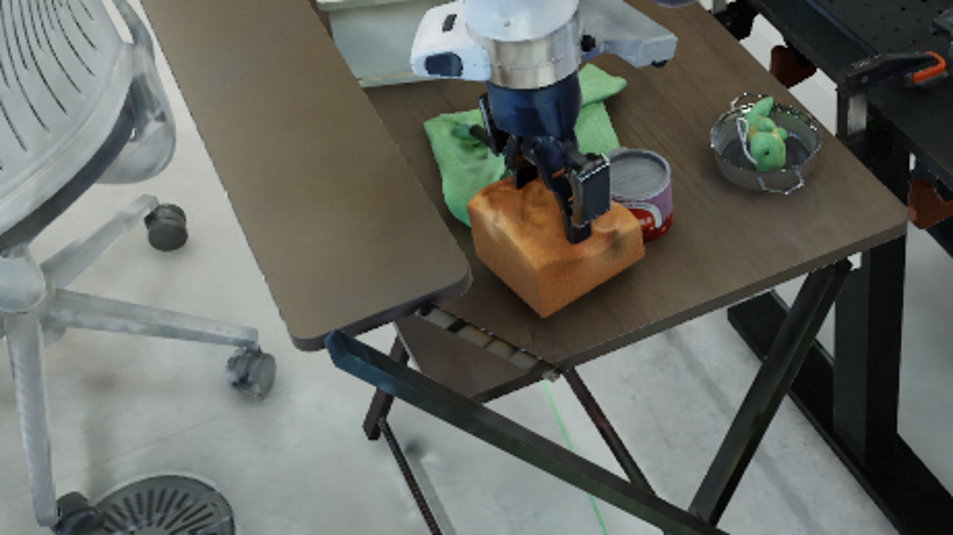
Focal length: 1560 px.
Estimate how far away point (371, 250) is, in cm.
122.4
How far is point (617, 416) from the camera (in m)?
2.141
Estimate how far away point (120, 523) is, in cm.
210.8
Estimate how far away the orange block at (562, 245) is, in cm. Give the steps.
Actual size ~ 10.4 cm
Opposite edges: (525, 186), (591, 291)
Size in the image = sqrt((591 - 525)**2 + (291 - 186)**2) = 124 px
Depth = focal length * actual size / size in the image = 1560 * 10.4 / 124 = 130.8 cm
